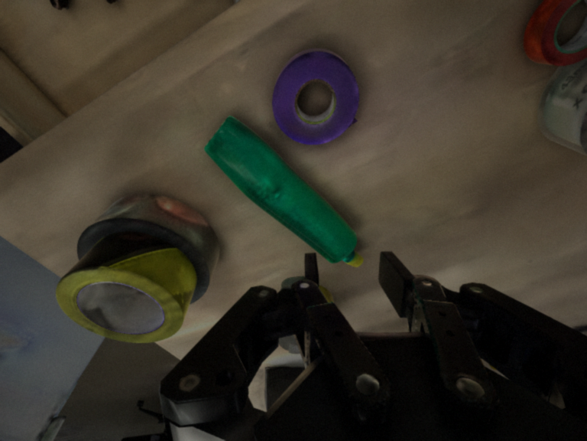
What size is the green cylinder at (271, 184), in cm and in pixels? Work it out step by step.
Actual span: about 20.0 cm
Edge pixels: (216, 131), (350, 261)
Span in the image = sqrt((350 - 216)^2 + (261 - 131)^2) = 187 px
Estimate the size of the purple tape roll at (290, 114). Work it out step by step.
Actual span: about 7.0 cm
Edge pixels: (273, 96), (359, 96)
Span in the image = 359 - 273 = 86 px
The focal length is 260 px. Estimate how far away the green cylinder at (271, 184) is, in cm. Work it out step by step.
Depth = focal length * actual span / span in the image = 260 * 20.0 / 187 = 27.8 cm
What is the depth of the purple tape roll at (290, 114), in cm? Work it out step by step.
Depth = focal length * actual span / span in the image = 260 * 7.0 / 86 = 21.2 cm
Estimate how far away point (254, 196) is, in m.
0.26
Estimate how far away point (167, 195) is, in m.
0.29
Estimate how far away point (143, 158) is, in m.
0.27
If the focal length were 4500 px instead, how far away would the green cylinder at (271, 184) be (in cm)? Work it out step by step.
Depth = focal length * actual span / span in the image = 4500 * 20.0 / 187 = 481.3 cm
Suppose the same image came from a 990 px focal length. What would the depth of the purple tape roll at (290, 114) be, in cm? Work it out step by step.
Depth = focal length * actual span / span in the image = 990 * 7.0 / 86 = 80.6 cm
